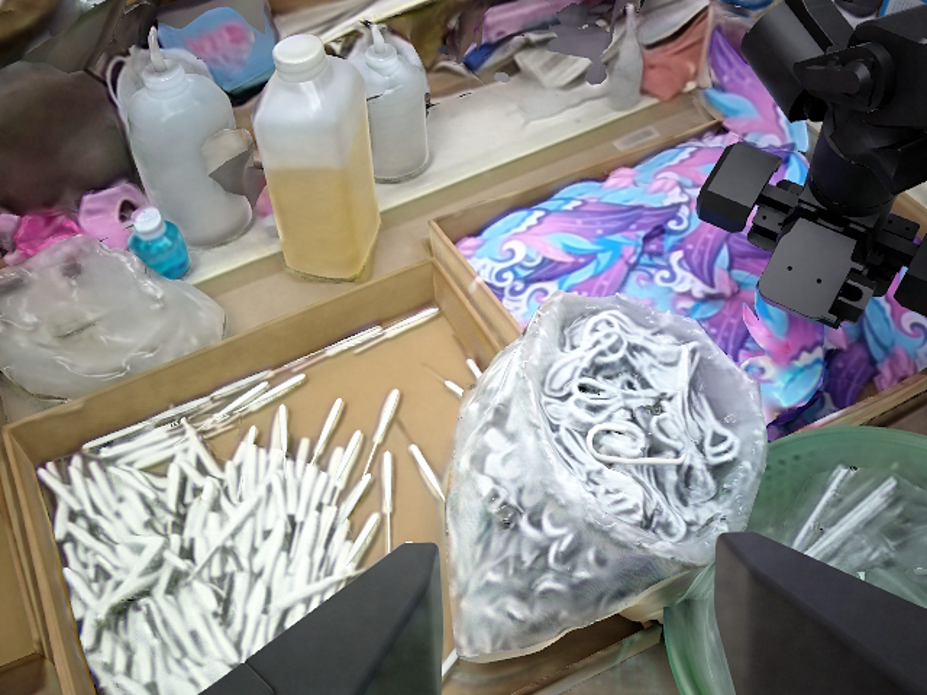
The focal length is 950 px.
How far are the pincers' tips from the point at (530,532)?

Distance from the claw tips to the point at (530,532) is estimated at 42.3 cm.

Is the target, the point at (582,533), left or right of where the fingers are?

For alignment with the point at (582,533), the direction of travel is right.

Compute the distance along the gripper's forward axis from the finger tips to the point at (523,526).

The fingertips would draw even with the point at (523,526) after a forward move of 38.8 cm.

How far is the point at (582,533) in front of your fingers, counting only the direction they point?

The approach depth from the fingertips to the point at (582,533) is about 36.3 cm.

